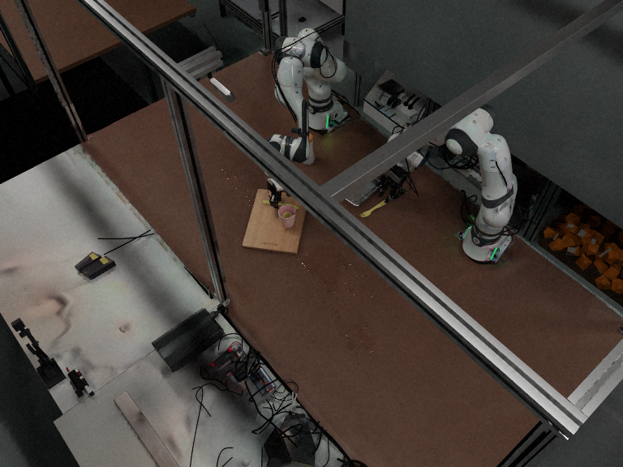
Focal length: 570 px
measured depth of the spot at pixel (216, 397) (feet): 6.9
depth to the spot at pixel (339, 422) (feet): 6.7
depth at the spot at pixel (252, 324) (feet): 7.5
